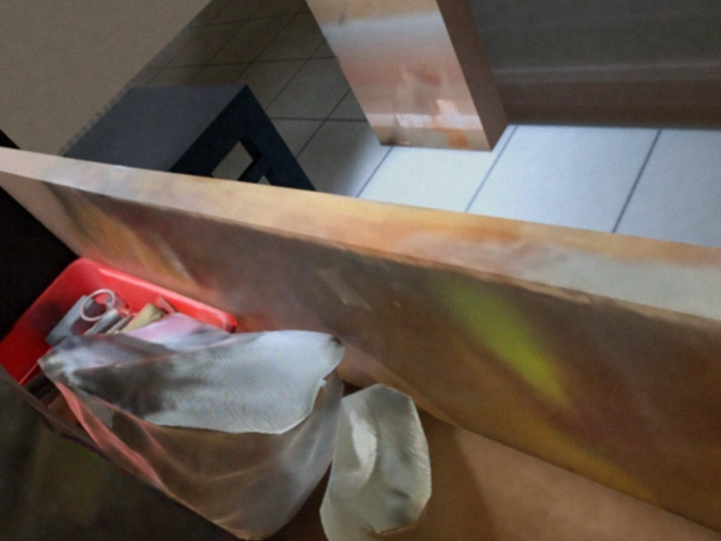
Q1. How far into the scene is the spot at pixel 487,370, counting from the camera?
A1. It's 20.6 cm away.

Q2. distance camera the spot at pixel 676,540
A2. Maybe 21.2 cm.

Q3. Which of these two is further from the camera: the spot at pixel 198,341, the spot at pixel 537,506?
A3. The spot at pixel 198,341, it's more distant.

Q4. Which is farther away in this picture, the spot at pixel 354,399 or the spot at pixel 679,109?
A4. The spot at pixel 679,109, it's more distant.

Q5. If you measured straight from the spot at pixel 198,341 to the spot at pixel 679,109 with a ruler, what would you get?
A5. Around 108.2 cm.

